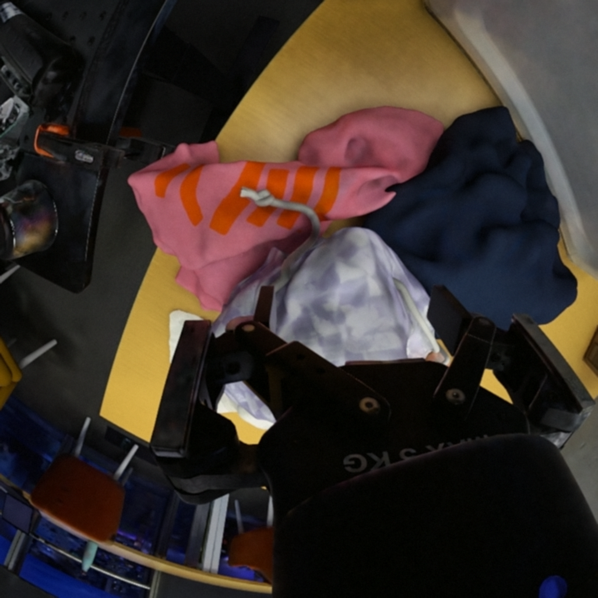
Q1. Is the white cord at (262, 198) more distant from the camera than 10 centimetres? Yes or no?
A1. yes

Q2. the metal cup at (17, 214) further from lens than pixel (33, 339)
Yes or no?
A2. no

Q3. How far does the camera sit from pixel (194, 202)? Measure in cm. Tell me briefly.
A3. The camera sees pixel (194, 202) at a depth of 19.3 centimetres.

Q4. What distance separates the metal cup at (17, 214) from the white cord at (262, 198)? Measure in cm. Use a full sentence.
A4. The white cord at (262, 198) lies at a distance from the metal cup at (17, 214) of about 22.9 centimetres.

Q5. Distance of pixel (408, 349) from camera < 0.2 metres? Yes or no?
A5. no

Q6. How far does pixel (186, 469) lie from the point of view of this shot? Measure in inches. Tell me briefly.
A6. The camera is separated from pixel (186, 469) by 2.5 inches.

